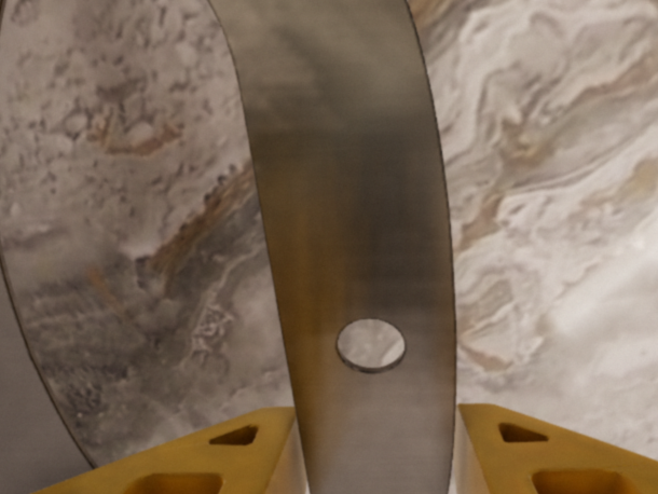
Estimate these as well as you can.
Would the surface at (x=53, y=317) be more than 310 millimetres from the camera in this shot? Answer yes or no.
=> no
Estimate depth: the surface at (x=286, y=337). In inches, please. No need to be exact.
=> 3 inches
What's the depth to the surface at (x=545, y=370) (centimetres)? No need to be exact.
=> 13 centimetres
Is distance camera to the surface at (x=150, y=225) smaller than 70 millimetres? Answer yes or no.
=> no
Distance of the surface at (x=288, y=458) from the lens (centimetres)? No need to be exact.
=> 8 centimetres
